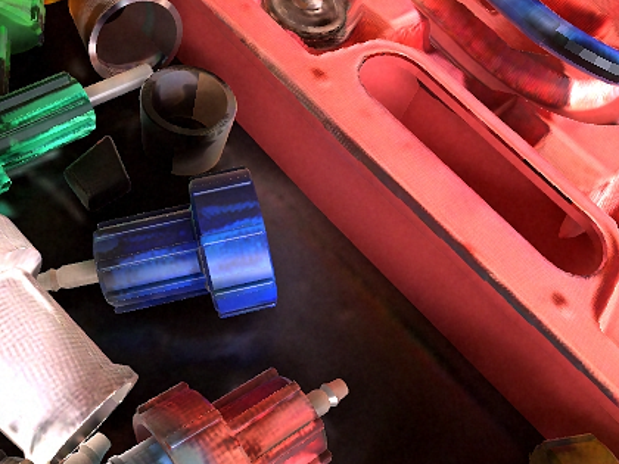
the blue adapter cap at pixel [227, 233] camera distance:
7.9 inches.
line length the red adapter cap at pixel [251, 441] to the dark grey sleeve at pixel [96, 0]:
7.6 inches.
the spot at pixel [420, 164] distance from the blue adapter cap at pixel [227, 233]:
3.3 inches.
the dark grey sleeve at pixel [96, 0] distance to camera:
10.2 inches.
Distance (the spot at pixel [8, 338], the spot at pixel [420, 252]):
5.8 inches.
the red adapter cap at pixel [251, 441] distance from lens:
7.0 inches.
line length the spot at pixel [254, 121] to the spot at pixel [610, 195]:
7.2 inches.
